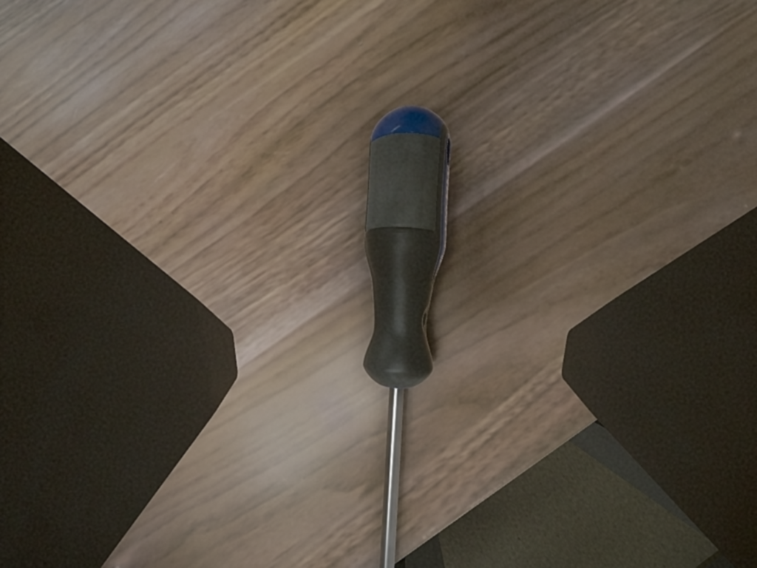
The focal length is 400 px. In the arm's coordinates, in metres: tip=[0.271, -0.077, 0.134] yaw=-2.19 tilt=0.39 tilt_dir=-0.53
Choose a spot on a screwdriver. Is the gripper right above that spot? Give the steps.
Screwdriver: pixel (398, 308)
Where the gripper would land: (397, 337)
Error right in the image ≈ 0.000 m
Error up in the image ≈ 0.011 m
Image right, in the arm's axes = (cos(yaw), sin(yaw)) = (cos(-2.19), sin(-2.19)) = (-0.580, -0.814)
Image up, in the arm's axes = (-sin(yaw), cos(yaw)) = (0.814, -0.580)
Move = error right × image right + error up × image up = 0.000 × (-0.580, -0.814) + 0.011 × (0.814, -0.580) = (0.009, -0.006) m
Target = tip + move = (0.271, -0.077) + (0.009, -0.006) = (0.280, -0.083) m
Length of the move = √(0.009² + (-0.006)²) = 0.011 m
Lined up (within 0.02 m)? 0.011 < 0.02, so yes
